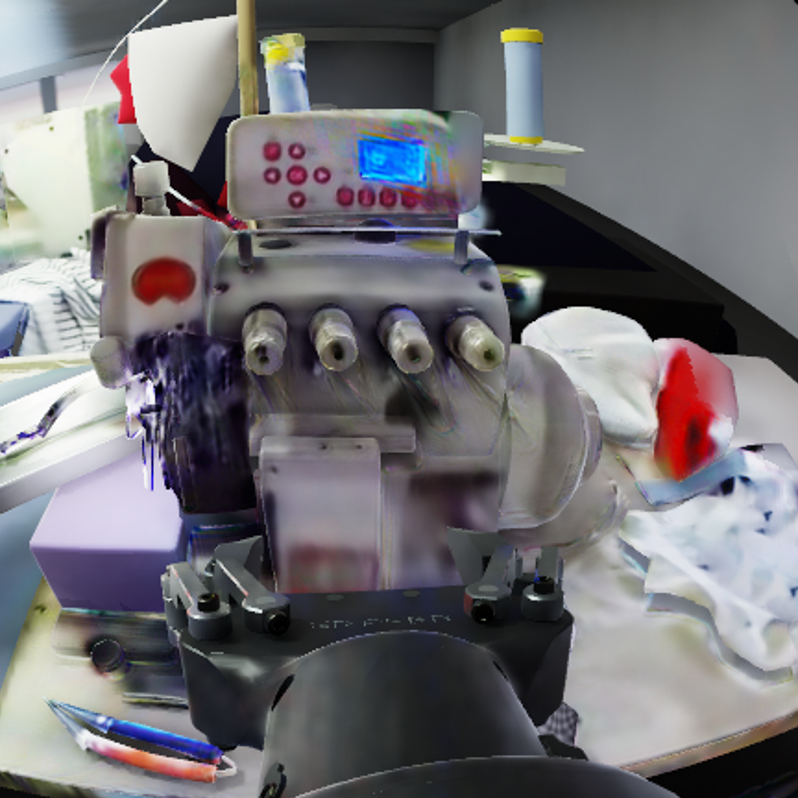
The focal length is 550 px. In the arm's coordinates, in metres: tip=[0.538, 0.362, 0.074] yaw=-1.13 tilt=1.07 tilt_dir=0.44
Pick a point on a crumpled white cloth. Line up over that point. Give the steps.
Crumpled white cloth: at (754, 593)
Spot straight below the gripper: (352, 692)
Gap right in the image ~ 0.325 m
Gap up in the image ~ 0.027 m
Image right, in the arm's axes = (cos(yaw), sin(yaw)) = (cos(-1.13), sin(-1.13)) = (0.427, -0.904)
Image up, in the arm's axes = (-sin(yaw), cos(yaw)) = (0.904, 0.427)
Move = gap right * image right + gap up * image up = 0.325 * (0.427, -0.904) + 0.027 * (0.904, 0.427) = (0.163, -0.282) m
Goal = tip + move = (0.538, 0.362) + (0.163, -0.282) = (0.701, 0.080) m
Distance to move = sqrt(0.163**2 + (-0.282)**2) = 0.326 m
Already lined up (within 0.02 m)? 0.326 >= 0.02, so no
